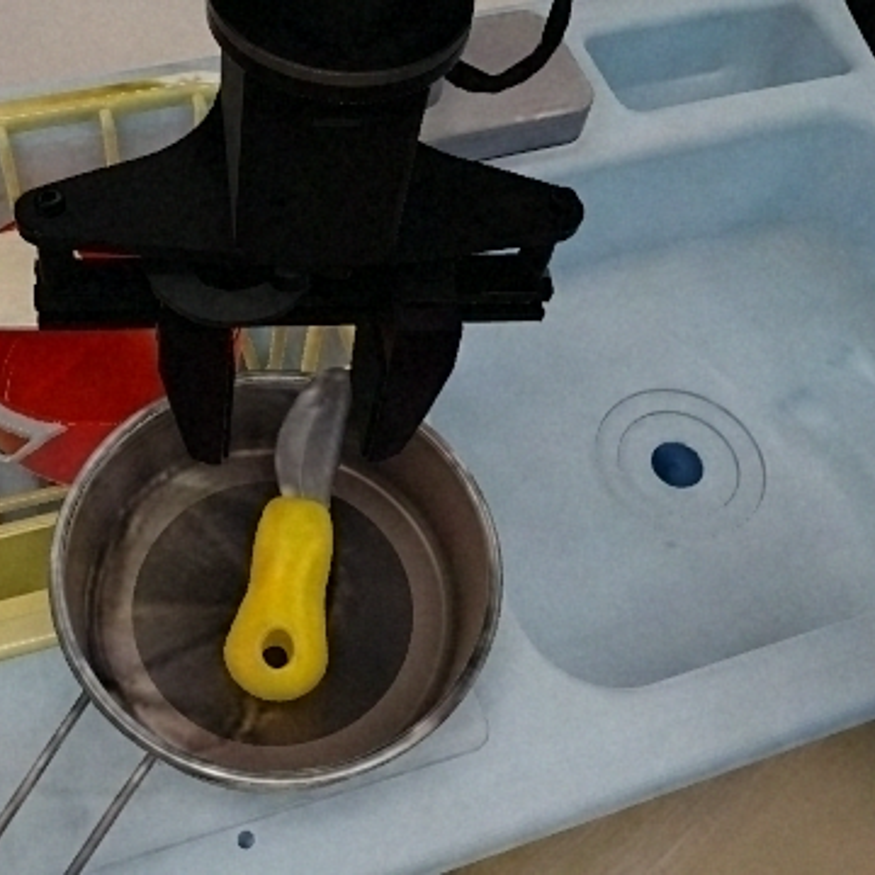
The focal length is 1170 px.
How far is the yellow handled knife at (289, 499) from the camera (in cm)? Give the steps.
Physical size ≈ 7.2 cm
Endpoints: (271, 699), (300, 391)
Apparent size = √((300 - 271)² + (699 - 391)²) = 309 px
Distance = focal length · physical size / apparent size = 1170 · 7.2 / 309 = 27.3 cm
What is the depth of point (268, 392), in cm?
28.4
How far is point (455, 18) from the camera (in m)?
0.170
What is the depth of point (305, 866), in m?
0.257
